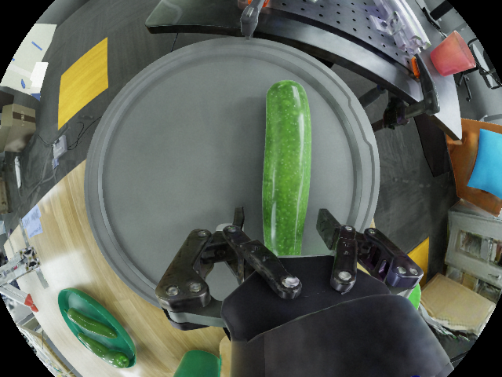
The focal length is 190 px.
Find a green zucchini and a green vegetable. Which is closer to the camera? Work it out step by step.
Green zucchini: at (290, 149), depth ≈ 14.0 cm
Green vegetable: at (123, 357), depth ≈ 17.2 cm
Depths: 14.0 < 17.2
Answer: green zucchini
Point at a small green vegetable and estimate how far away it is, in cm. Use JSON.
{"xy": [110, 333], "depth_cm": 17.3}
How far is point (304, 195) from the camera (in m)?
0.15
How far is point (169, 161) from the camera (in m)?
0.18
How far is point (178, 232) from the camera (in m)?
0.18
